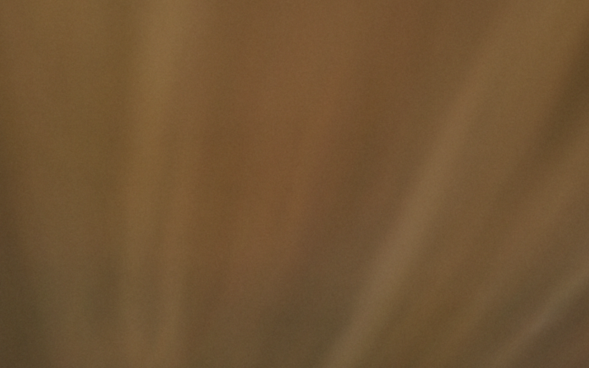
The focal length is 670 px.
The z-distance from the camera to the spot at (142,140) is 29.9 centimeters.
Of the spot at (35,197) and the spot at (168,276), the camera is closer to the spot at (35,197).
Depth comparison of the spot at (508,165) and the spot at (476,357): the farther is the spot at (476,357).
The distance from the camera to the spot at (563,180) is 34.3 centimeters.
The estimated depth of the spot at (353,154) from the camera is 31.6 centimeters.
